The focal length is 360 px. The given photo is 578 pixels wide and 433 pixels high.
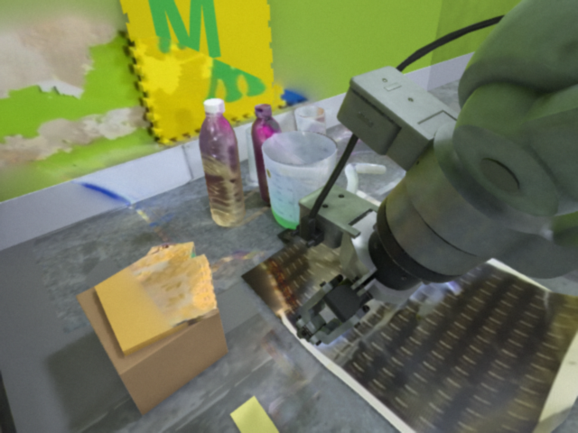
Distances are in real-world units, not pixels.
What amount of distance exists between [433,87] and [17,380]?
1326mm

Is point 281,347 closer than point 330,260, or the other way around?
point 281,347

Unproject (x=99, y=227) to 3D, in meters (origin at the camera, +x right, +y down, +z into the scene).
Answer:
(-0.348, 0.021, 0.664)

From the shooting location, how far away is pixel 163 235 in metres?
0.639

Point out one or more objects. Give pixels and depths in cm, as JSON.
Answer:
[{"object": "clear bottle", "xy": [225, 187], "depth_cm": 59.5}, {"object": "yellow strip", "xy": [258, 422], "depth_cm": 37.7}, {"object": "yellow slab", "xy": [185, 276], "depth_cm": 43.0}, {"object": "carton", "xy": [172, 366], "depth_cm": 38.6}]

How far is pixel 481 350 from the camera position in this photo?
0.435 meters

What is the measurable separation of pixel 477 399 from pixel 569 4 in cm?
39.6

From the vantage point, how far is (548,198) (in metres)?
0.136

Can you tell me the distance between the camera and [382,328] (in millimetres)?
465

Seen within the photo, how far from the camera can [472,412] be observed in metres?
0.378

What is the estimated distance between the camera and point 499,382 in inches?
15.87

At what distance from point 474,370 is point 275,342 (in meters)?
0.235

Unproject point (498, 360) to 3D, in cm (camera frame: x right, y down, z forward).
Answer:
(24.6, 16.9, 42.4)

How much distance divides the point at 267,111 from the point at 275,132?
1.50 inches

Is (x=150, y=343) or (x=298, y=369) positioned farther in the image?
(x=298, y=369)

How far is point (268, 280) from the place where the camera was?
0.540 m

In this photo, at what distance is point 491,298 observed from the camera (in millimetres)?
499

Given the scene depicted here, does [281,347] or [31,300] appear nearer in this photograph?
[281,347]
